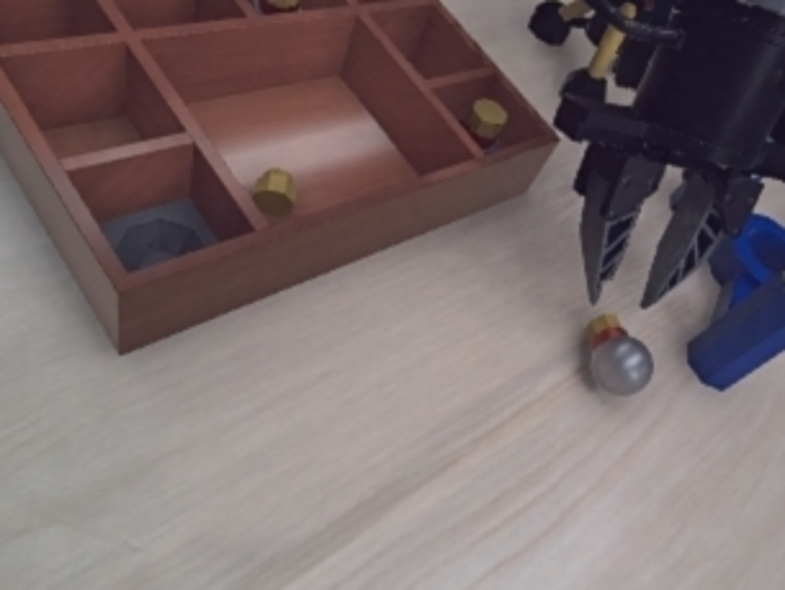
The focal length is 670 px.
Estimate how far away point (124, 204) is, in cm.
30.3
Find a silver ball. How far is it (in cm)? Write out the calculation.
Location: (626, 372)
Edge pixels: (621, 327), (621, 396)
Size in the image = 396 - 327 = 69 px
Real size ≈ 3.8 cm
Depth = focal length · real size / size in the image = 670 · 3.8 / 69 = 36.9 cm
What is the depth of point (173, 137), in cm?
29.6
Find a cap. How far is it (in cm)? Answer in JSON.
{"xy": [281, 191], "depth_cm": 33.9}
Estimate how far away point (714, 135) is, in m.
0.304
